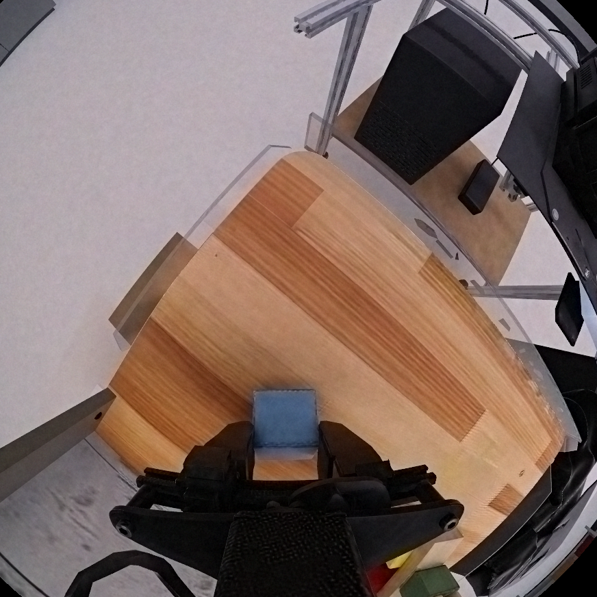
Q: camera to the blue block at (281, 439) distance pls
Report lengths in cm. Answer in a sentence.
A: The distance from the camera to the blue block at (281, 439) comes out to 10.8 centimetres.
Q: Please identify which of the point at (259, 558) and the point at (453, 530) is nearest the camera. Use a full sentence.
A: Out of the point at (259, 558) and the point at (453, 530), closest to the camera is the point at (259, 558).
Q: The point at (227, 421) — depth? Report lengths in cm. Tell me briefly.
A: The point at (227, 421) is at a depth of 14.9 centimetres.
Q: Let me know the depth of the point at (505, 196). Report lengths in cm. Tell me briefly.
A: The point at (505, 196) is at a depth of 54.2 centimetres.
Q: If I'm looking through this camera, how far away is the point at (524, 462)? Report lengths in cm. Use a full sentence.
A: The point at (524, 462) has a depth from the camera of 16.8 centimetres.
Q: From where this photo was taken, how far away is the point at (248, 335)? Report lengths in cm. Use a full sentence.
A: Looking through the camera, the point at (248, 335) is about 14.8 centimetres away.
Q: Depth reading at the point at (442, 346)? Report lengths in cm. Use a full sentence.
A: From the viewpoint of this photo, the point at (442, 346) is 15.6 centimetres away.
